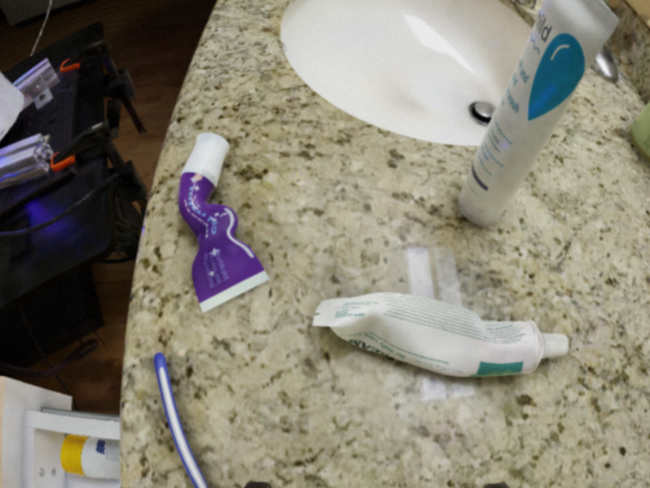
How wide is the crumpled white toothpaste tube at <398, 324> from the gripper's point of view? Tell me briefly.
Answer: I'd estimate 4.2 cm.
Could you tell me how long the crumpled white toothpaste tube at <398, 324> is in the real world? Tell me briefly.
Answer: I'd put the crumpled white toothpaste tube at <398, 324> at 14.2 cm.
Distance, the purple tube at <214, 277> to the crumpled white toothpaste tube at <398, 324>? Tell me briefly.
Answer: 13.1 cm
